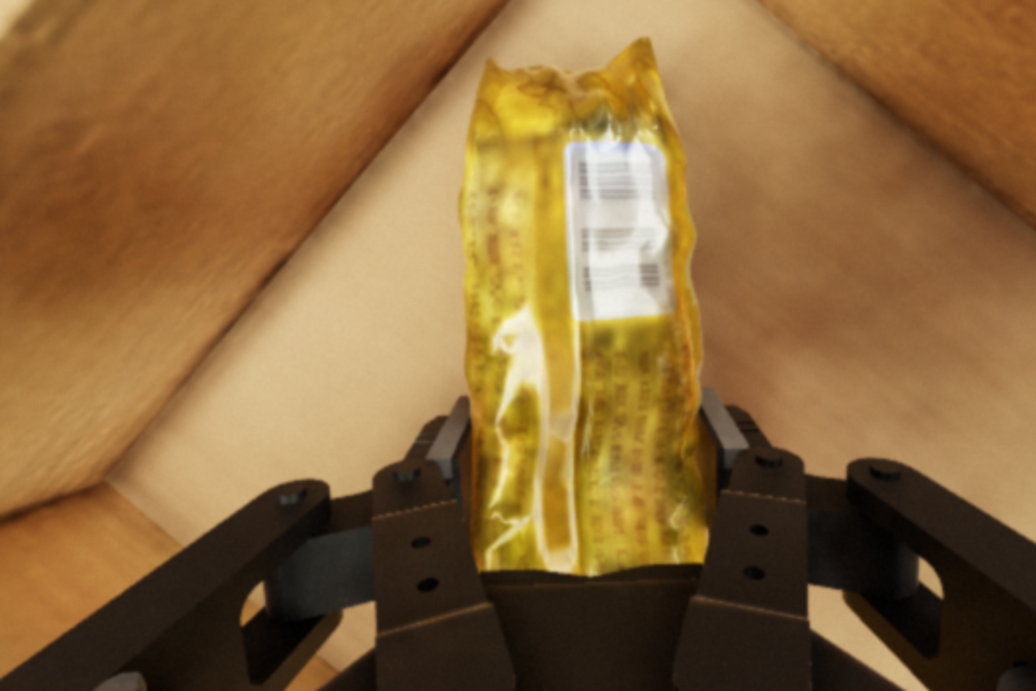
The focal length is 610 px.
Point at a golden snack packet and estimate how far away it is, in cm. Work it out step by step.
Position in the image: (576, 481)
Endpoints: (462, 312), (698, 303)
Apparent span = sqrt((698 - 462)**2 + (312 - 303)**2) = 236 px
True span ~ 5.0 cm
Distance from the camera = focal length * true span / apparent span = 610 * 5.0 / 236 = 12.9 cm
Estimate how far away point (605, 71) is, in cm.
14.7
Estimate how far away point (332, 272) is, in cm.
18.8
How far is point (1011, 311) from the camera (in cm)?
19.1
